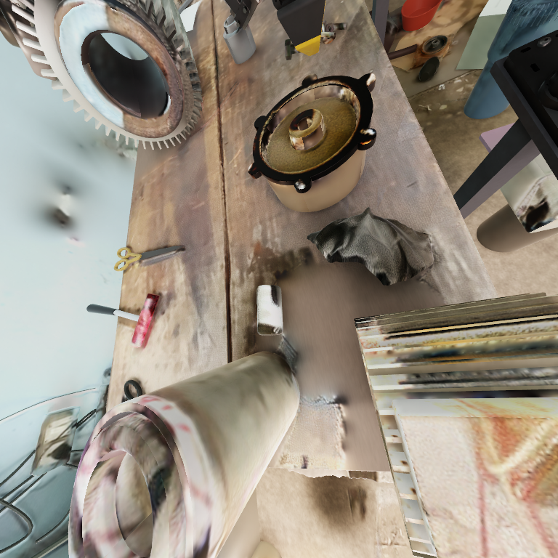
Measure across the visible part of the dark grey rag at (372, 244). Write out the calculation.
Physical size ≈ 14.9 cm
Opposite edges: (327, 225), (427, 267)
Apparent size = √((427 − 327)² + (267 − 225)²) = 108 px
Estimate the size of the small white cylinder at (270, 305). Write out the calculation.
Physical size ≈ 8.1 cm
Opposite edges: (270, 284), (270, 335)
Apparent size = 335 − 284 = 51 px
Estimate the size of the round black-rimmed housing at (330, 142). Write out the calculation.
Physical size ≈ 19.0 cm
Opposite edges: (253, 142), (374, 142)
Apparent size = 374 − 253 = 121 px
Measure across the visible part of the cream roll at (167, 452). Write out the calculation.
Physical size ≈ 12.7 cm
Opposite edges: (103, 416), (249, 498)
Apparent size = √((249 − 103)² + (498 − 416)²) = 167 px
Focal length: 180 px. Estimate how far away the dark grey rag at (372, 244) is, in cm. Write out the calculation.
Depth = focal length × physical size ÷ apparent size = 180 × 14.9 ÷ 108 = 24.8 cm
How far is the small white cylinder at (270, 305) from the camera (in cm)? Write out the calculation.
Depth = focal length × physical size ÷ apparent size = 180 × 8.1 ÷ 51 = 28.6 cm
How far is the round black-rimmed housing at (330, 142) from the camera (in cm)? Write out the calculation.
Depth = focal length × physical size ÷ apparent size = 180 × 19.0 ÷ 121 = 28.3 cm
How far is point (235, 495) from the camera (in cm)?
12.8
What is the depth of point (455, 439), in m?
0.092
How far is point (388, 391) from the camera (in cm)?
12.7
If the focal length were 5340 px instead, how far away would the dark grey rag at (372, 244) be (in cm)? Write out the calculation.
Depth = focal length × physical size ÷ apparent size = 5340 × 14.9 ÷ 108 = 736.7 cm
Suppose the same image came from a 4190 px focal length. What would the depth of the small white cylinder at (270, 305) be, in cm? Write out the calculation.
Depth = focal length × physical size ÷ apparent size = 4190 × 8.1 ÷ 51 = 665.5 cm
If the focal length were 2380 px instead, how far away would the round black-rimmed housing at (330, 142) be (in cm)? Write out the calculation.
Depth = focal length × physical size ÷ apparent size = 2380 × 19.0 ÷ 121 = 373.7 cm
